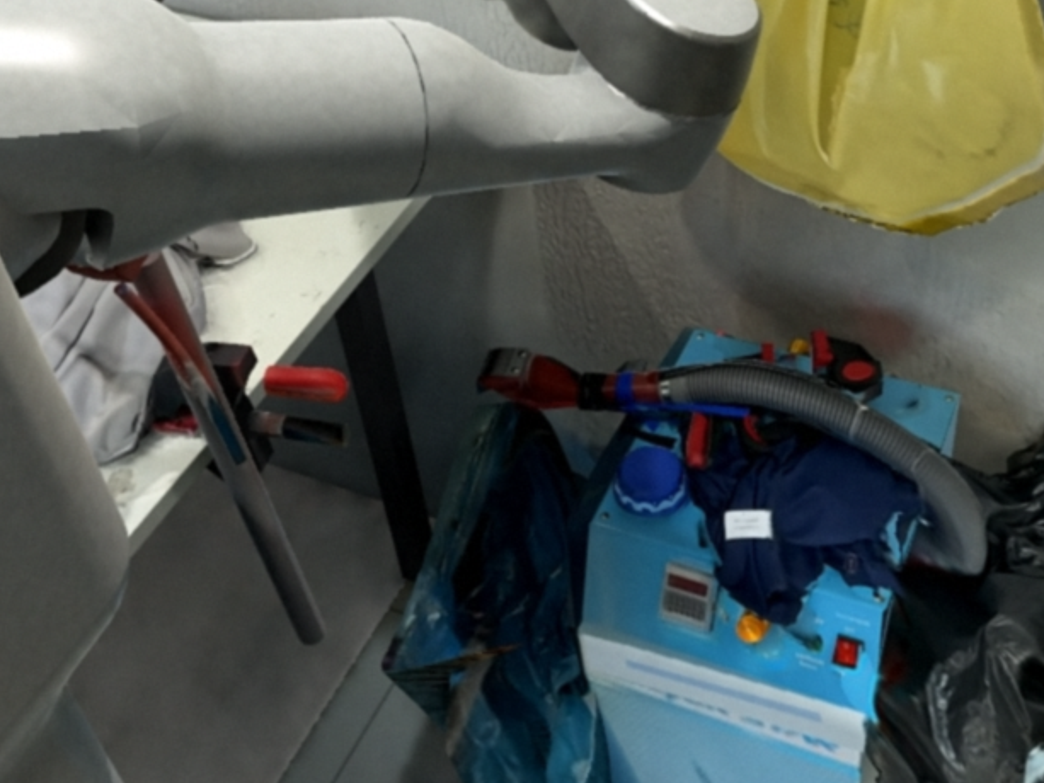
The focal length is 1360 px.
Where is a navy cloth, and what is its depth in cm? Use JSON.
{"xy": [787, 484], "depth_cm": 122.0}
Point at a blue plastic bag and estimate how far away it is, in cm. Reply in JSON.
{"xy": [525, 761], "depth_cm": 150.3}
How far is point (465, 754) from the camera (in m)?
1.47
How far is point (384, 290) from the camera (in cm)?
174.9
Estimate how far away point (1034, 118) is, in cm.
98.0
